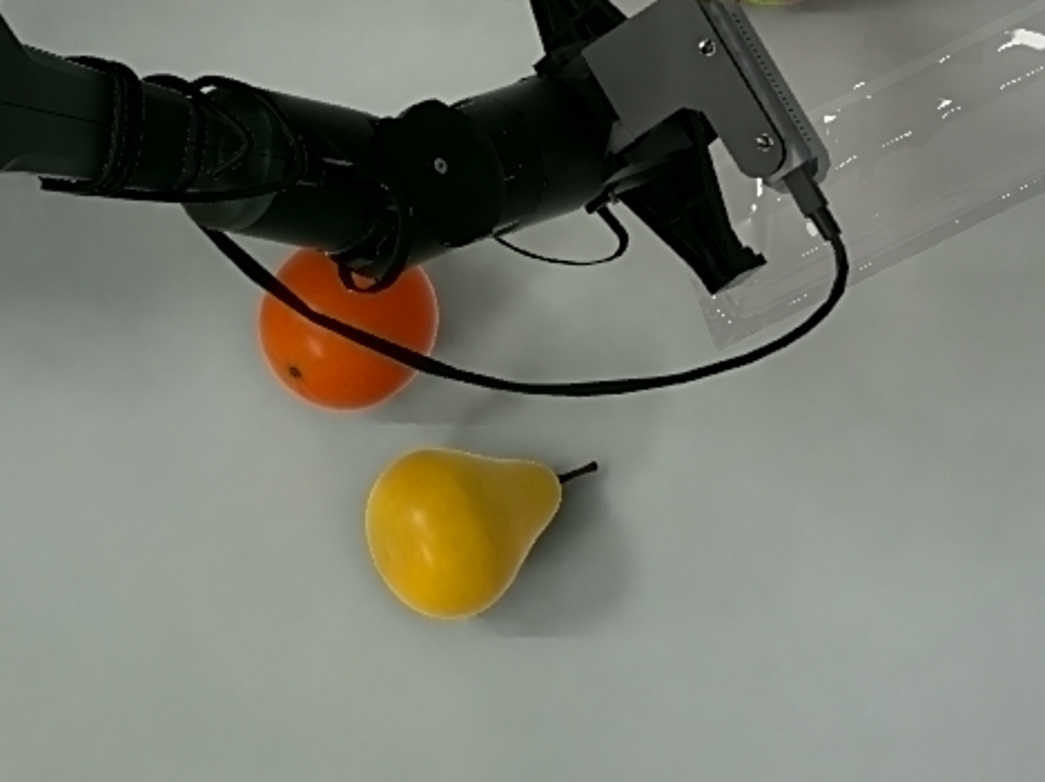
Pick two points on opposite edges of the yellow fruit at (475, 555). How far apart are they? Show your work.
Actual span ≈ 6.8 cm
Endpoints: (470, 614), (484, 456)
Span in pixels = √((484 − 470)² + (614 − 456)²) = 159 px
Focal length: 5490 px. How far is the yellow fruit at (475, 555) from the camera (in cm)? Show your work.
Distance from the camera = focal length × actual span / span in pixels = 5490 × 6.8 / 159 = 234.8 cm
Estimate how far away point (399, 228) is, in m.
2.108
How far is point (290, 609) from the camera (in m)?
2.410
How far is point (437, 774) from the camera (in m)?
2.398
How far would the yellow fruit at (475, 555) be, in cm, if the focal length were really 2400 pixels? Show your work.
Distance from the camera = focal length × actual span / span in pixels = 2400 × 6.8 / 159 = 102.6 cm
